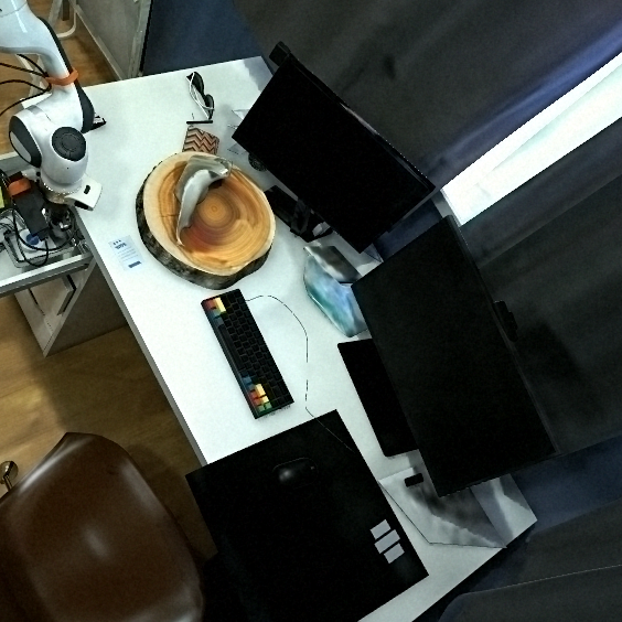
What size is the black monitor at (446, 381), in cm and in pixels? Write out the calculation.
Physical span ≈ 55.3 cm
Edge pixels: (392, 254), (489, 480)
Span in pixels = √((489 - 392)² + (480 - 254)²) = 246 px
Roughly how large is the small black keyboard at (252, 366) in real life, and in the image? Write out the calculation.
Physical span ≈ 30.5 cm
Edge pixels: (219, 294), (274, 411)
Span in pixels = √((274 - 219)² + (411 - 294)²) = 129 px
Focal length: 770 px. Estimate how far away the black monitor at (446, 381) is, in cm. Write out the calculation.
Depth = focal length · physical span / span in pixels = 770 · 55.3 / 246 = 173.1 cm
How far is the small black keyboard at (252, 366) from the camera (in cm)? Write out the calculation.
Depth = focal length · physical span / span in pixels = 770 · 30.5 / 129 = 182.1 cm
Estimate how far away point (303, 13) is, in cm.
191.7
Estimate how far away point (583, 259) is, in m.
1.561
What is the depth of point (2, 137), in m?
2.671
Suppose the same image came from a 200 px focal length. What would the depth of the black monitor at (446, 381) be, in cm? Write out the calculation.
Depth = focal length · physical span / span in pixels = 200 · 55.3 / 246 = 45.0 cm
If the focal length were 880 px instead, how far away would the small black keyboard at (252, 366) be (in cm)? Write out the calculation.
Depth = focal length · physical span / span in pixels = 880 · 30.5 / 129 = 208.1 cm
